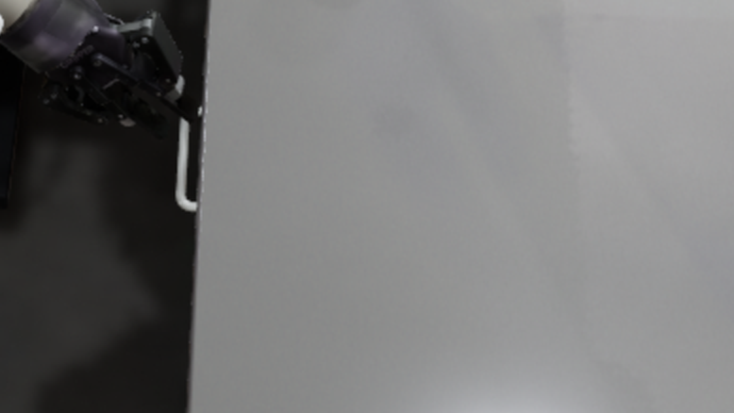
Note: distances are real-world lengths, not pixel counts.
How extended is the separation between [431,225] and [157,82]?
261 mm

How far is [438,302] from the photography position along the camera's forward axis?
51.90 inches

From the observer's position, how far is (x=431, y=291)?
132.3cm

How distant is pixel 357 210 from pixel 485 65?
182 mm

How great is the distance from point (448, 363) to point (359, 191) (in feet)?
0.518

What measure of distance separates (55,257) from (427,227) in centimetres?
109.1

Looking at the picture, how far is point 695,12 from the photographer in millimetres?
1502

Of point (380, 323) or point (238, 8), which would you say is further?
point (238, 8)

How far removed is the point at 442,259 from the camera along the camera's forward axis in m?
1.339

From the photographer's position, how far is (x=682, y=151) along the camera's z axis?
1422 millimetres

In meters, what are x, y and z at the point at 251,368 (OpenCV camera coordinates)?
(-0.082, 0.116, 1.270)

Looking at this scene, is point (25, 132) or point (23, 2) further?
point (25, 132)

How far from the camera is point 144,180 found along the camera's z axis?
2.424 m

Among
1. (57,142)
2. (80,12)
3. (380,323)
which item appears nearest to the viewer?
(380,323)

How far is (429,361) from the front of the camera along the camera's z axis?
1291 millimetres

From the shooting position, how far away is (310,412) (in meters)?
1.257

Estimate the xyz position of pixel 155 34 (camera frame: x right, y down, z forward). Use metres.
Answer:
(-0.166, -0.135, 1.396)
